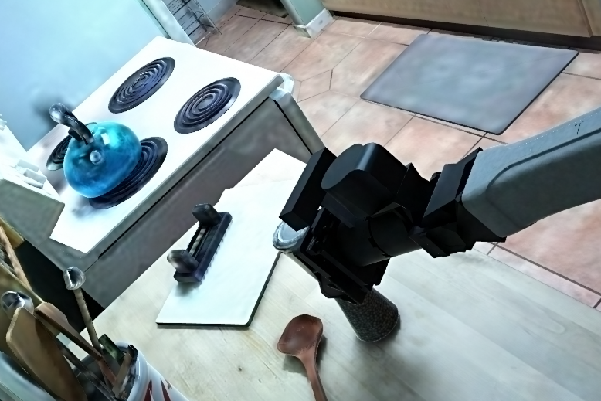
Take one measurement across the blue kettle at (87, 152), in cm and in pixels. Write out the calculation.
True span ≈ 16.3 cm
Edge pixels: (75, 190), (98, 122)
Apparent span = √((98 - 75)² + (190 - 122)²) = 72 px
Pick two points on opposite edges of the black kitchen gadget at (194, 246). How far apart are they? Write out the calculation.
True span ≈ 14.0 cm
Edge pixels: (177, 281), (214, 207)
Apparent span = √((214 - 177)² + (281 - 207)²) = 83 px
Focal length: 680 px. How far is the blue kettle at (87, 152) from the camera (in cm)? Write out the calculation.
Depth = focal length × true span / apparent span = 680 × 16.3 / 72 = 153.9 cm
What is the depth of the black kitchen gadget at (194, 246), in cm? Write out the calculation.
Depth = focal length × true span / apparent span = 680 × 14.0 / 83 = 114.7 cm
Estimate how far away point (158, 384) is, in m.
0.804
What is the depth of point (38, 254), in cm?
186.3
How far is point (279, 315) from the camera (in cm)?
98.0
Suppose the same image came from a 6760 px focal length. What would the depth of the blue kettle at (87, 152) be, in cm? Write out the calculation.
Depth = focal length × true span / apparent span = 6760 × 16.3 / 72 = 1530.4 cm
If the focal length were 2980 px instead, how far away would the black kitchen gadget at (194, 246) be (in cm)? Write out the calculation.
Depth = focal length × true span / apparent span = 2980 × 14.0 / 83 = 502.7 cm
